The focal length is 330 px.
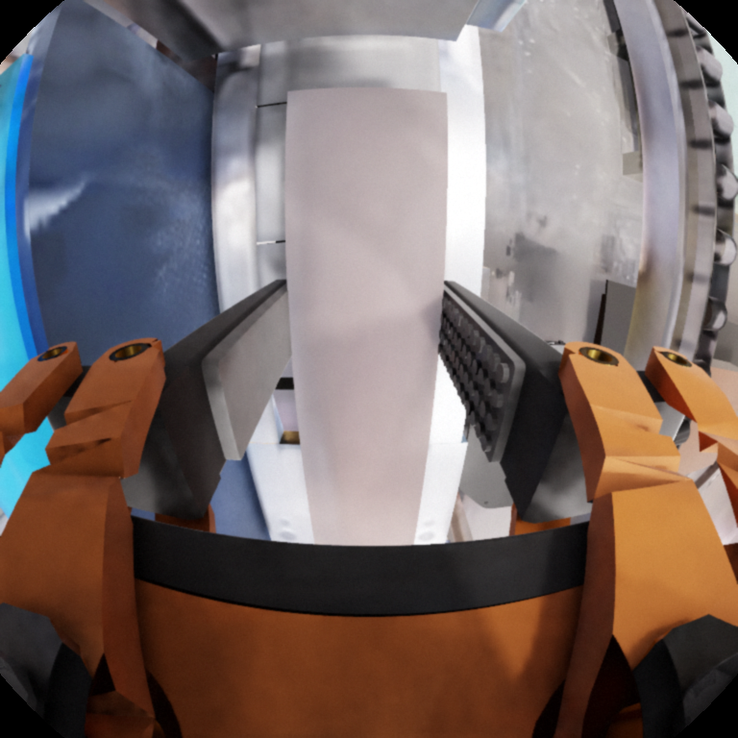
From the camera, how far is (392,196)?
0.081 m

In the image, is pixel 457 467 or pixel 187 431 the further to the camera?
pixel 457 467

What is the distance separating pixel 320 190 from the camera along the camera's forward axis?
80mm

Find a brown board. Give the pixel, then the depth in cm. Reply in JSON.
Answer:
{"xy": [379, 248], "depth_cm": 8.7}

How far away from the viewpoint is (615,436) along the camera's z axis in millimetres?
21

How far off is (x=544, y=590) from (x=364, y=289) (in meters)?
0.085

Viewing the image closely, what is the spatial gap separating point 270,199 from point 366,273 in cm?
6.8

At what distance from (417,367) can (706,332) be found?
25.8 centimetres

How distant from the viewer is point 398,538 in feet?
0.434

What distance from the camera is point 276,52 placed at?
0.092m

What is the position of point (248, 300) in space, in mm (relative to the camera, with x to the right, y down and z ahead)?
(-30, -17, 77)

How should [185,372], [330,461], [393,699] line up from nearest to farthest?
[393,699]
[185,372]
[330,461]

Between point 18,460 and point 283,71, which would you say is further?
point 283,71

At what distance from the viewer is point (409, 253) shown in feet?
0.287

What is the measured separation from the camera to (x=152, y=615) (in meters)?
0.013

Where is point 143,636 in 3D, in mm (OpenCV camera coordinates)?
(-13, 15, 11)

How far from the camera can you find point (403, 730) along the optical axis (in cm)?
0.8

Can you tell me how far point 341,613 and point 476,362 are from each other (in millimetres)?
55
